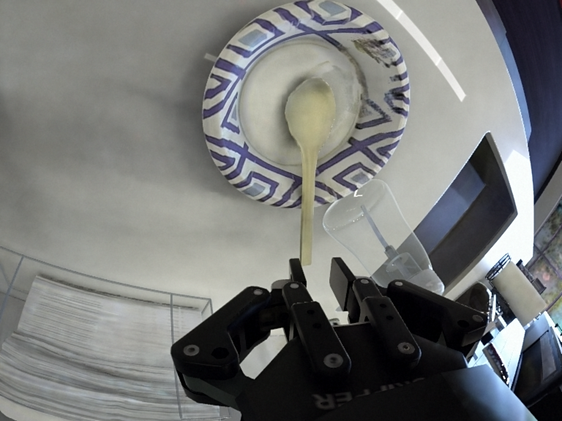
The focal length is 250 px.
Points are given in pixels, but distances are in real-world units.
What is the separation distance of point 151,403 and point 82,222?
185 mm

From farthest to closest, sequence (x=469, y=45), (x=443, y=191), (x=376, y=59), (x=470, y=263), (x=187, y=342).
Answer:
(x=470, y=263)
(x=443, y=191)
(x=469, y=45)
(x=376, y=59)
(x=187, y=342)

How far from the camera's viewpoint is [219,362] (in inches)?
2.64

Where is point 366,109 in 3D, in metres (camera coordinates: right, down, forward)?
(0.072, -0.084, 0.185)

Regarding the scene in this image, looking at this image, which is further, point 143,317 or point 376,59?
point 143,317

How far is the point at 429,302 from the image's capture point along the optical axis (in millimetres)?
98

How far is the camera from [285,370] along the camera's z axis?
0.068m

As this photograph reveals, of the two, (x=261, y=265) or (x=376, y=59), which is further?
(x=261, y=265)

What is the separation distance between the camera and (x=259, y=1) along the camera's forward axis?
0.120 meters

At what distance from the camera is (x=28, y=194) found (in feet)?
0.461

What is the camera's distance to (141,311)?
25.2cm

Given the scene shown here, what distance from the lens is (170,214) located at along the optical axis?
205 millimetres

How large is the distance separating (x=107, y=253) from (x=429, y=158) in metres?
0.374

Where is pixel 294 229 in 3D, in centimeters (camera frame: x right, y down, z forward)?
(1.4, 2.1, 26.1)

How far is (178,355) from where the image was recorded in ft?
0.222

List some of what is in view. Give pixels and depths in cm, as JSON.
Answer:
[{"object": "spoon", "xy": [312, 95], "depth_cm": 17.1}]

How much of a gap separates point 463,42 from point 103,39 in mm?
318

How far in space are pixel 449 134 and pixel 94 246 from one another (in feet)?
1.353
